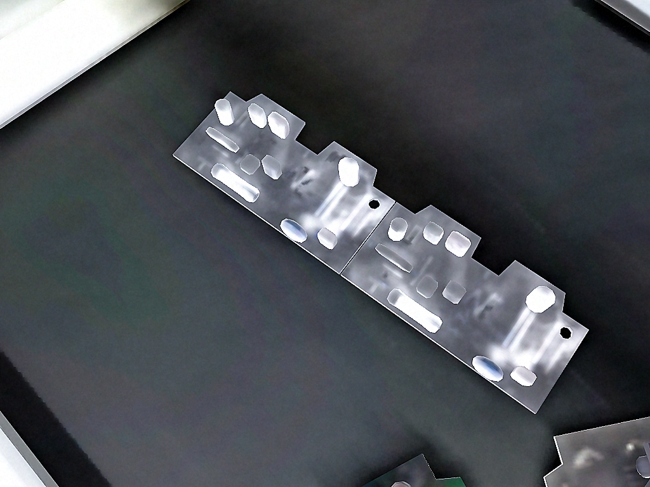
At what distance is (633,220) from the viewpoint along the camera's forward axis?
0.220 meters

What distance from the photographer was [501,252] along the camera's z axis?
218 mm

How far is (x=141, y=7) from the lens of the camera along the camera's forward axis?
238 millimetres

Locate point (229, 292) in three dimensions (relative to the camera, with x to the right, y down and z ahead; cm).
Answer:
(-3.3, 1.7, 21.6)

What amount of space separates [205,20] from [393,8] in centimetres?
7.6

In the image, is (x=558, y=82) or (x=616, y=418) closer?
(x=616, y=418)

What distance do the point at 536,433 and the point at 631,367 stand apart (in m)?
0.039

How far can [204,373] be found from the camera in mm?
207

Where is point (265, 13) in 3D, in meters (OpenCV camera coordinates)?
(-0.024, -0.093, 0.254)

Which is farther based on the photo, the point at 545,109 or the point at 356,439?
the point at 545,109

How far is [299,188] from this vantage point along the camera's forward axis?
0.226m

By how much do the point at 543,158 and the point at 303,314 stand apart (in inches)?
4.12

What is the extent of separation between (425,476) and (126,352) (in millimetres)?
105

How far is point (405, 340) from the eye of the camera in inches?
8.22

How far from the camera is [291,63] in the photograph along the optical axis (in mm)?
246

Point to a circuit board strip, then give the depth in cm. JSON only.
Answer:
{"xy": [317, 217], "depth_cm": 22.2}

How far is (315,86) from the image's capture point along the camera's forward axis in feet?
0.794
